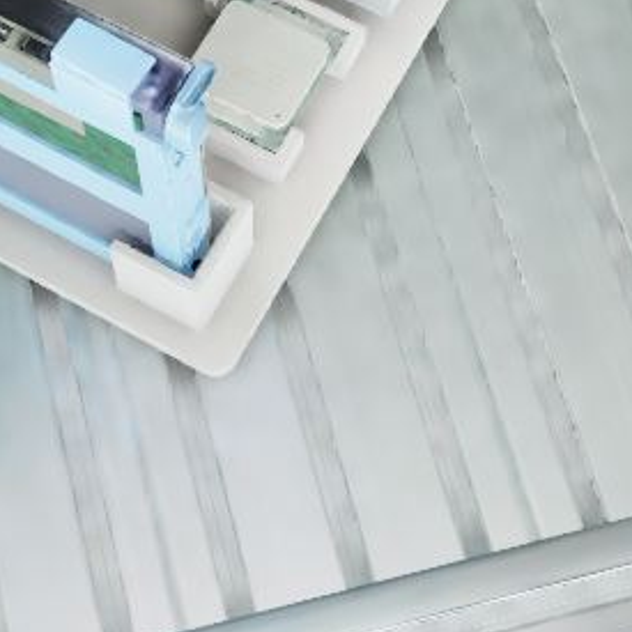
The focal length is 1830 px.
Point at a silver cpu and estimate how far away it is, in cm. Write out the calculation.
Position in the image: (293, 47)
Edges: (221, 126), (290, 11)
Size in the image = √((290 - 221)² + (126 - 11)²) = 134 px
True size ≈ 5.1 cm
Depth = focal length × true size / size in the image = 1830 × 5.1 / 134 = 69.6 cm
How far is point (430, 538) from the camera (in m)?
0.601
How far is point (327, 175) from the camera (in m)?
0.651
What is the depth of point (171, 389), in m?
0.627
